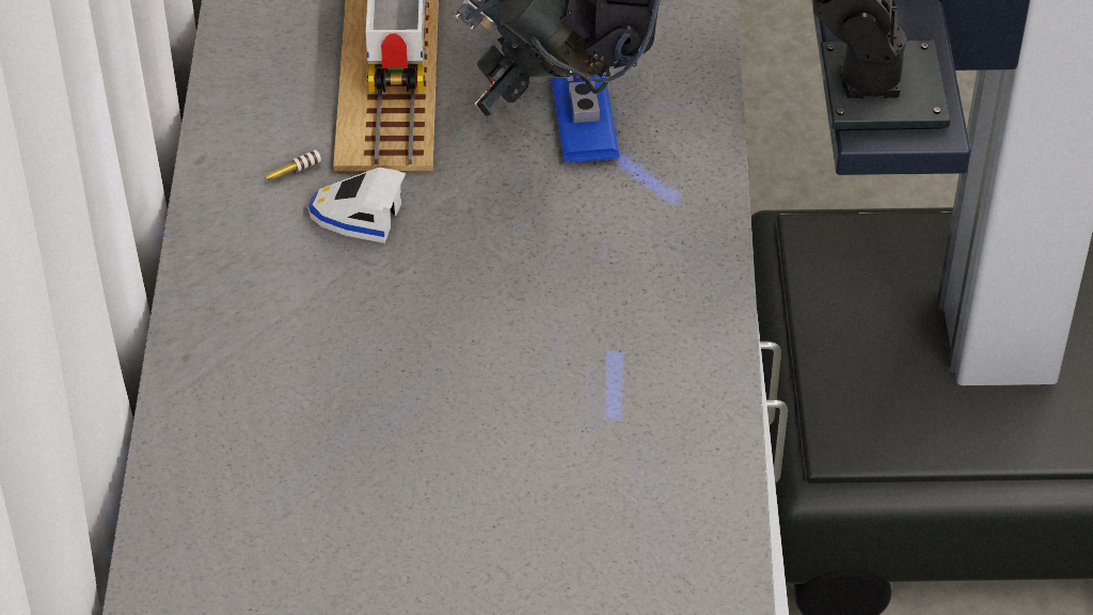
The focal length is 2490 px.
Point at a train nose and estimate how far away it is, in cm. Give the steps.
Pixel: (354, 195)
Edge pixels: (316, 192), (399, 208)
Span in pixels = √((399 - 316)² + (208 - 192)²) = 85 px
Actual span ≈ 8.9 cm
Depth = focal length × actual span / span in pixels = 2490 × 8.9 / 85 = 260.7 cm
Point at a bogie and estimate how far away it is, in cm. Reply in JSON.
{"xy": [379, 76], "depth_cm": 271.0}
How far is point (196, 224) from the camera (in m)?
2.61
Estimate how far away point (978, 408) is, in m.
3.15
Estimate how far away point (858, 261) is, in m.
3.32
